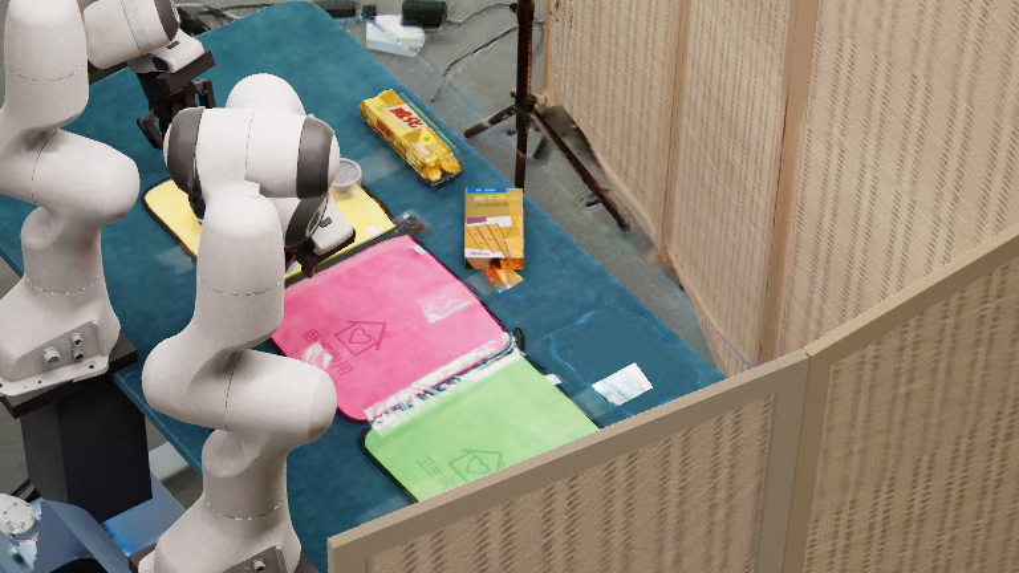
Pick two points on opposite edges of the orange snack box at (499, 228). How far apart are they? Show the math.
Physical size ≈ 8.8 cm
Opposite edges: (464, 228), (522, 228)
Size in the image = 522 - 464 = 58 px
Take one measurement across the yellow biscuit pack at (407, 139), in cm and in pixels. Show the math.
Physical size ≈ 6.3 cm
Opposite edges: (396, 151), (425, 123)
Size in the image = √((425 - 396)² + (151 - 123)²) = 40 px
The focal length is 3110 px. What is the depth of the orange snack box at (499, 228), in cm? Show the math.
Distance from the camera = focal length · physical size / size in the image = 3110 · 8.8 / 58 = 471.9 cm
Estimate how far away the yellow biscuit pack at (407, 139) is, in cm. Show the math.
Distance from the camera = focal length · physical size / size in the image = 3110 · 6.3 / 40 = 489.8 cm
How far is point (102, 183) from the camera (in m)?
4.24
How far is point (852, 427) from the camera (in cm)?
338.8
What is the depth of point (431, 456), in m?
4.41
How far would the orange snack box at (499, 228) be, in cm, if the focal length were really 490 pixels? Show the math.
Distance from the camera = focal length · physical size / size in the image = 490 · 8.8 / 58 = 74.3 cm
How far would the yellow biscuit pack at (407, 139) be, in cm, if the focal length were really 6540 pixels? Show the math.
Distance from the camera = focal length · physical size / size in the image = 6540 · 6.3 / 40 = 1030.0 cm
